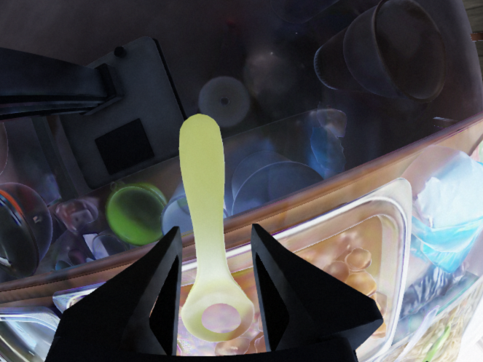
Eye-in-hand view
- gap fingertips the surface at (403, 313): 36.7 cm
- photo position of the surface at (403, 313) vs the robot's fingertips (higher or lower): lower
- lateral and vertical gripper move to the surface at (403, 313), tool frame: right: 29.1 cm, down: 22.4 cm
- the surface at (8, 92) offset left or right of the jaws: left: 33.9 cm
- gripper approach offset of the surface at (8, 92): 21.9 cm
